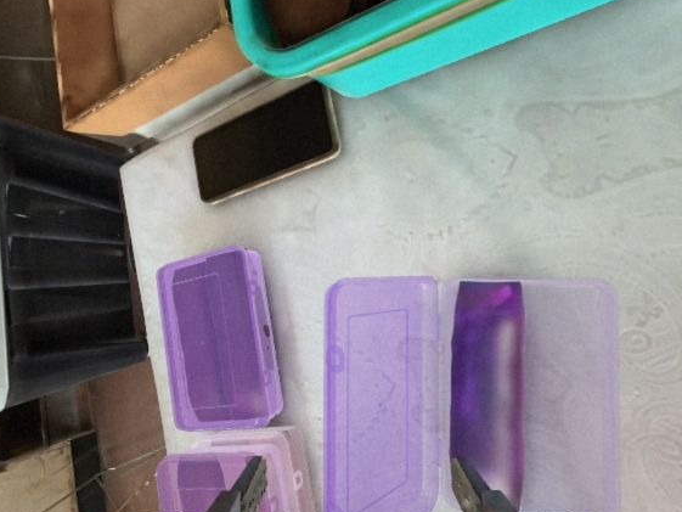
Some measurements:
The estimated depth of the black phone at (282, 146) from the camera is 368 mm.
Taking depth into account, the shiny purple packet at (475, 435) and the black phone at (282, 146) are 272 mm apart.
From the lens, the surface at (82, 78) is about 458 mm away.
